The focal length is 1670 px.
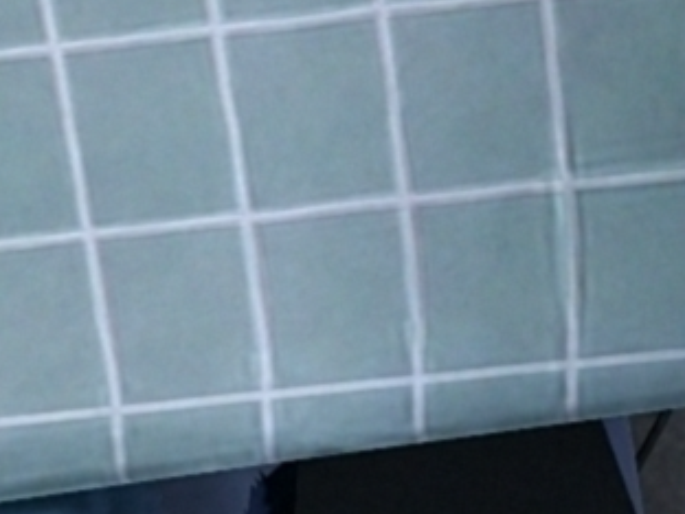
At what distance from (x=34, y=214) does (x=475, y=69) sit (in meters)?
0.114

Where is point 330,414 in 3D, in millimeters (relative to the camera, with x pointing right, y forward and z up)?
(-3, 428, -40)

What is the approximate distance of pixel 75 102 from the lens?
0.402 m

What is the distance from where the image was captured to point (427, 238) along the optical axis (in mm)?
413

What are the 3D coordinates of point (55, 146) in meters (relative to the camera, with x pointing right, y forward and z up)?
(-0.070, 0.405, 0.027)

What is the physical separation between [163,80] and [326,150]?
4.3 centimetres

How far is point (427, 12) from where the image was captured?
15.58 inches

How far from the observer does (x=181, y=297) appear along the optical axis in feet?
1.370

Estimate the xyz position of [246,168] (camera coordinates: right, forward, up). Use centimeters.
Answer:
(-2.3, 40.7, 2.2)

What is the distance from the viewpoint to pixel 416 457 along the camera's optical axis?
29.67 inches

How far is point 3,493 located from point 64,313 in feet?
0.176

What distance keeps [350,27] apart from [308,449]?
0.110 metres

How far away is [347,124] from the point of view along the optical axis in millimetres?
404

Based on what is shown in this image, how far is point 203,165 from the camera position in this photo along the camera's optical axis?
407 mm

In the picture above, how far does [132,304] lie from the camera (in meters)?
0.418

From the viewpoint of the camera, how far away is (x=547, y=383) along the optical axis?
42.5 cm
